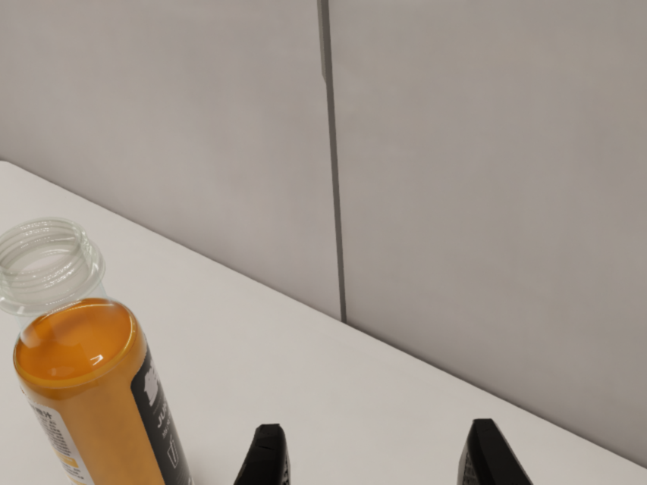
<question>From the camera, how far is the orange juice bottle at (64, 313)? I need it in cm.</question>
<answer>27.3 centimetres</answer>
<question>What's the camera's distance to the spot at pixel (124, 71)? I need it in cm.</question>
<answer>47.6 centimetres</answer>
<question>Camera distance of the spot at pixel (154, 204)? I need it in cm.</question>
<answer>55.2 centimetres</answer>
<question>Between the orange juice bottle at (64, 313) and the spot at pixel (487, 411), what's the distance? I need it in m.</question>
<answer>0.253 metres</answer>
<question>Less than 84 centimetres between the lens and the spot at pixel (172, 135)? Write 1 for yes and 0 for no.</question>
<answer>1</answer>
